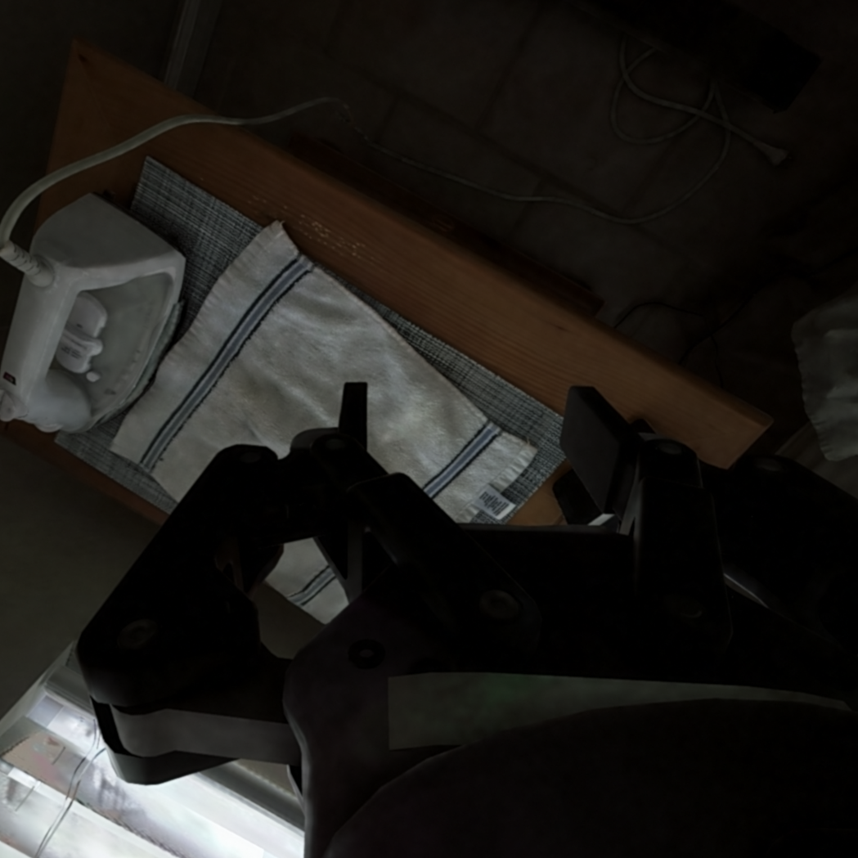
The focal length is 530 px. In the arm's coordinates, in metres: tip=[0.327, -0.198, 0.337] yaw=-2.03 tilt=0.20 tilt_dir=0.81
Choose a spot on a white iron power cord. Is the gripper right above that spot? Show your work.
White iron power cord: pixel (20, 205)
Where the gripper would land: (475, 276)
Gap right in the image ≈ -0.271 m
Gap up in the image ≈ 0.052 m
Image right, in the arm's axes = (cos(yaw), sin(yaw)) = (cos(-2.03), sin(-2.03)) = (-0.443, -0.896)
Image up, in the arm's axes = (-sin(yaw), cos(yaw)) = (0.896, -0.443)
Move = gap right · image right + gap up · image up = -0.271 · (-0.443, -0.896) + 0.052 · (0.896, -0.443) = (0.167, 0.220) m
Target = tip + move = (0.327, -0.198) + (0.167, 0.220) = (0.494, 0.022) m
Distance to move = √(0.167² + 0.220²) = 0.276 m
Lined up (within 0.02 m)? 0.276 ≥ 0.02, so no
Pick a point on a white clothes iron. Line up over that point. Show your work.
White clothes iron: pixel (104, 359)
Where the gripper would land: (475, 276)
Gap right in the image ≈ -0.319 m
Gap up in the image ≈ -0.081 m
Image right, in the arm's axes = (cos(yaw), sin(yaw)) = (cos(-2.03), sin(-2.03)) = (-0.443, -0.896)
Image up, in the arm's axes = (-sin(yaw), cos(yaw)) = (0.896, -0.443)
Move = gap right · image right + gap up · image up = -0.319 · (-0.443, -0.896) + (-0.081) · (0.896, -0.443) = (0.069, 0.322) m
Target = tip + move = (0.327, -0.198) + (0.069, 0.322) = (0.396, 0.124) m
Distance to move = √(0.069² + 0.322²) = 0.329 m
Lined up before the move (within 0.02 m)? 0.329 ≥ 0.02, so no
